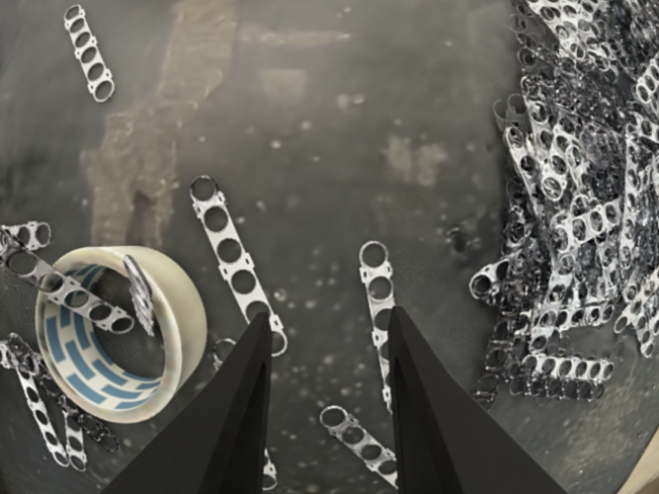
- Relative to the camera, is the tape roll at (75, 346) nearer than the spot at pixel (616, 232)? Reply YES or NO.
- YES
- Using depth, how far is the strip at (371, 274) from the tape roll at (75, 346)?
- Just about 18.8cm.
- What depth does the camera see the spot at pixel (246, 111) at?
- The camera is 19.7cm from the spot at pixel (246, 111).
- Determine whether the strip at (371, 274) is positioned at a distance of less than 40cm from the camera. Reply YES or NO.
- YES
